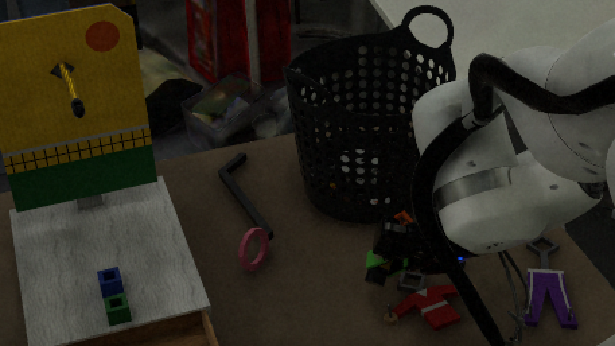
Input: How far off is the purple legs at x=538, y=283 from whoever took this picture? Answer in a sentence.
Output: Along the camera's viewing axis, the purple legs at x=538, y=283 is 1.32 metres out.
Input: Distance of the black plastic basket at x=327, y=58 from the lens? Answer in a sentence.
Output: In camera coordinates, the black plastic basket at x=327, y=58 has a depth of 1.52 metres.
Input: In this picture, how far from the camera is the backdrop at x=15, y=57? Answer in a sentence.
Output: The distance from the camera to the backdrop at x=15, y=57 is 1.25 metres.
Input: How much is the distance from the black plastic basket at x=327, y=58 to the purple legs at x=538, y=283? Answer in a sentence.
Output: The distance separating the black plastic basket at x=327, y=58 and the purple legs at x=538, y=283 is roughly 0.47 metres.
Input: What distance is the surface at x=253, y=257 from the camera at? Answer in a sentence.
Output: Relative to the camera, the surface at x=253, y=257 sits at a depth of 1.40 metres.
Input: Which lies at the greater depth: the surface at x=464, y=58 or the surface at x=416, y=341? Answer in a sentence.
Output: Of the surface at x=464, y=58 and the surface at x=416, y=341, the one with the larger depth is the surface at x=464, y=58.
